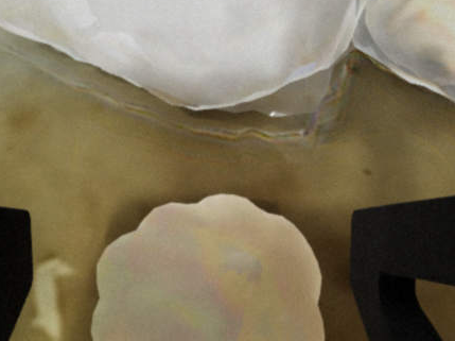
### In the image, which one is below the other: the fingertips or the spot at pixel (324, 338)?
In the image, the spot at pixel (324, 338) is below the fingertips.

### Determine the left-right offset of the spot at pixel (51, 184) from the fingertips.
0.040 m to the left, roughly.

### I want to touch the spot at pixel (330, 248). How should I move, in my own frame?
0.035 m to the right, 0.015 m down and 0.034 m forward to get there.

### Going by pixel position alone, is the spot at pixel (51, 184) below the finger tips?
No.

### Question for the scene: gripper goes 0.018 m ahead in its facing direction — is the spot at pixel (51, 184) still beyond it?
yes

